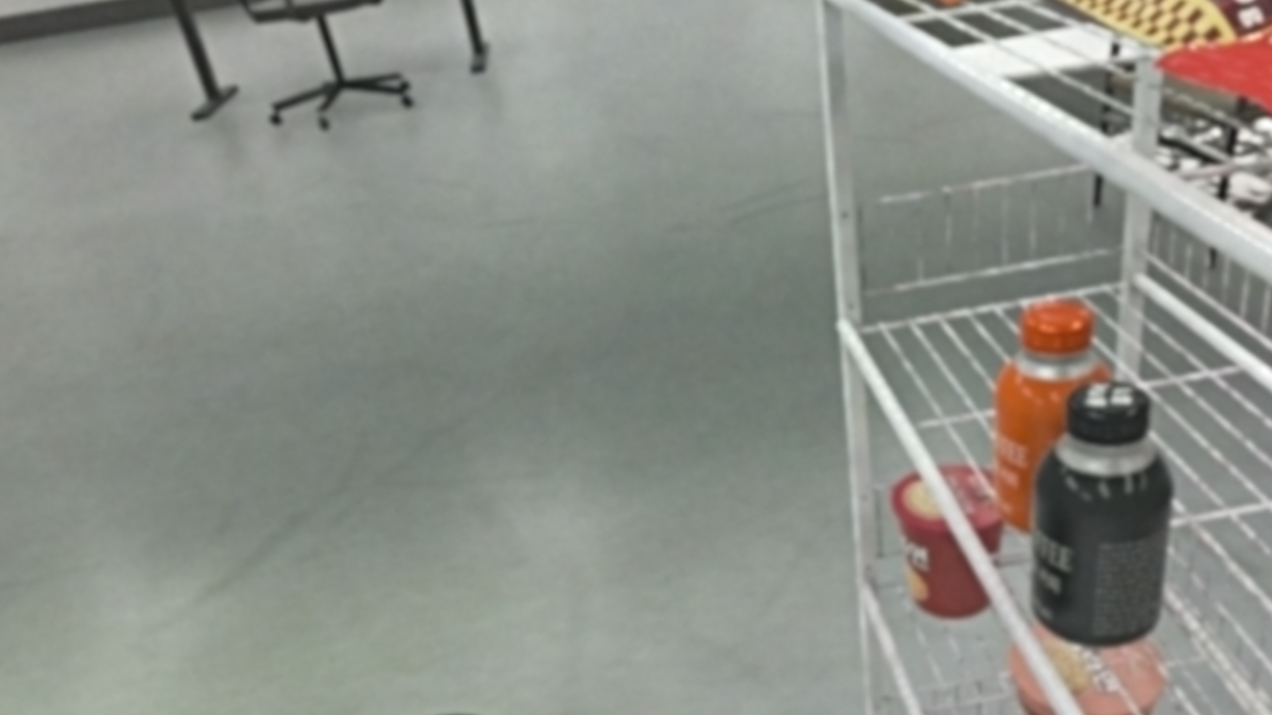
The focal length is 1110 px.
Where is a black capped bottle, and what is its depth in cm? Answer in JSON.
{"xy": [1106, 424], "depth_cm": 49.8}
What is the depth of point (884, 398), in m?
0.793
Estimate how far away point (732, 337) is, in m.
2.337
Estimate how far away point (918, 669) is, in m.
1.407
